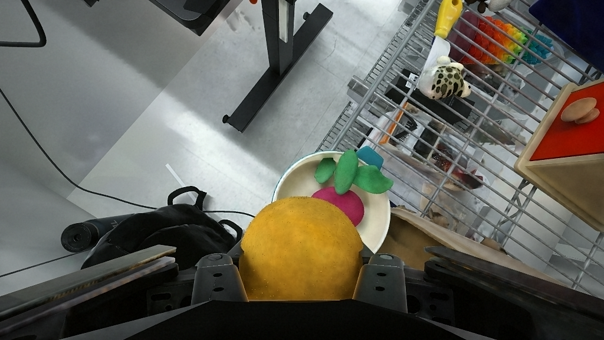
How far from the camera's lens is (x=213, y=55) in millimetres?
1070

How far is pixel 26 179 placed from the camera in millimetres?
948

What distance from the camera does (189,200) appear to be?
101.9 centimetres

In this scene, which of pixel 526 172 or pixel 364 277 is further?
pixel 526 172

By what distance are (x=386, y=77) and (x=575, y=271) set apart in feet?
3.44

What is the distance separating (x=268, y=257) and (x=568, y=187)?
40.6 centimetres

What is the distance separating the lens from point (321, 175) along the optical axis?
28.7 cm

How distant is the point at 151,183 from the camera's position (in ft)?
3.33

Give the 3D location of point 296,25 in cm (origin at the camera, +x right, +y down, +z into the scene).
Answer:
(-2.2, -63.4, 110.6)

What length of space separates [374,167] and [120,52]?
124.2 cm

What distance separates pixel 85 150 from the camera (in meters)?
1.00

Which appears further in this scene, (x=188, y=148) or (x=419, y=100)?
(x=188, y=148)

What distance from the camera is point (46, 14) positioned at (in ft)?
3.39

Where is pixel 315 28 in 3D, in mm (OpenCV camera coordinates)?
(55, -562, 1005)

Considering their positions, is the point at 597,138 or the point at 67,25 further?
the point at 67,25

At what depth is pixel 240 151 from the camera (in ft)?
3.44

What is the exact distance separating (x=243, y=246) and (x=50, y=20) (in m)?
1.50
